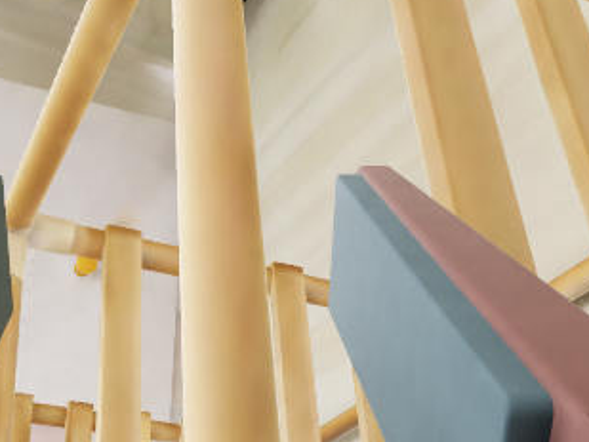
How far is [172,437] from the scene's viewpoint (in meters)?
0.699

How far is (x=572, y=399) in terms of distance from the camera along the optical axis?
0.052 metres

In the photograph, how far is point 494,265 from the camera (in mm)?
74

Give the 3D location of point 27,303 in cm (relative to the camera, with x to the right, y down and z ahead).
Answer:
(-27.9, 8.7, 82.9)

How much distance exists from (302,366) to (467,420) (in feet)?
1.356

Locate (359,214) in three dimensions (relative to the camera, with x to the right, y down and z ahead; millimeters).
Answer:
(7, -1, 94)

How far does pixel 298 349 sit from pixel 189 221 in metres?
0.317

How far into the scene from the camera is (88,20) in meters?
0.307

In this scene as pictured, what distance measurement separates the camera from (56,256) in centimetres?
86.4

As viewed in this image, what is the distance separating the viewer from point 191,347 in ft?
0.493

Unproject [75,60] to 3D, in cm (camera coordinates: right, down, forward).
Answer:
(-8.8, -6.4, 32.2)

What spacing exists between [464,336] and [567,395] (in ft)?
0.034

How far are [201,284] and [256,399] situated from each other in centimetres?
2.5

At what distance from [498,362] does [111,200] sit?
35.16 inches

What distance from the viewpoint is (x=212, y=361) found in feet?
0.479

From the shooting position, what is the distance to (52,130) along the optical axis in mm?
353

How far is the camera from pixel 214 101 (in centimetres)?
17.8
